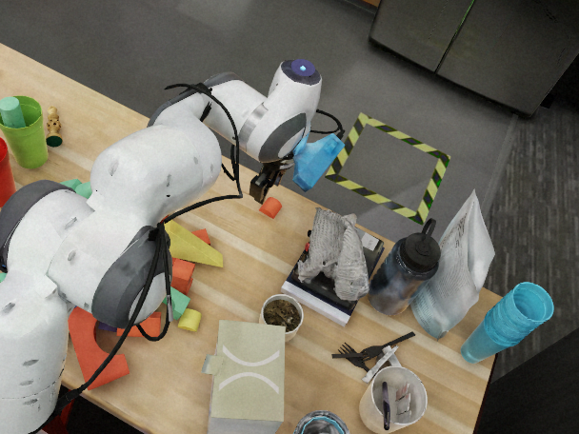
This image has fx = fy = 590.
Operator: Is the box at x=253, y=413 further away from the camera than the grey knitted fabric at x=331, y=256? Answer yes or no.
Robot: No.
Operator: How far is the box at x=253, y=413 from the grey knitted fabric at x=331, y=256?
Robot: Close to 360 mm.
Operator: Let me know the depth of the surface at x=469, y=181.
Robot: Approximately 2762 mm.
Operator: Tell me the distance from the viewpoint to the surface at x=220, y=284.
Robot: Roughly 1203 mm.
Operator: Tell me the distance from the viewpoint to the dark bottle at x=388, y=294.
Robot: I'd estimate 1164 mm.
